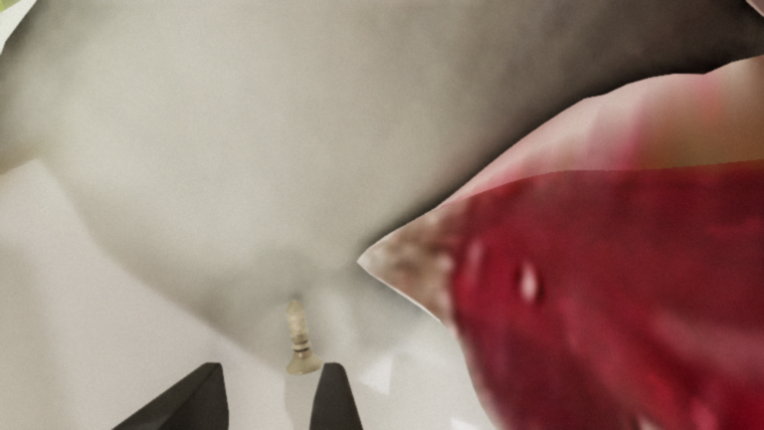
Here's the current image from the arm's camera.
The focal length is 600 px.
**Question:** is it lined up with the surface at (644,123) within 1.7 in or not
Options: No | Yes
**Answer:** No

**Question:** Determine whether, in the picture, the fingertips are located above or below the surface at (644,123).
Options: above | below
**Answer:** below

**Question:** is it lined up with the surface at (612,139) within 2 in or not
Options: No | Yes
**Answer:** No

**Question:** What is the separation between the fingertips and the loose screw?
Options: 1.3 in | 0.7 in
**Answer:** 0.7 in

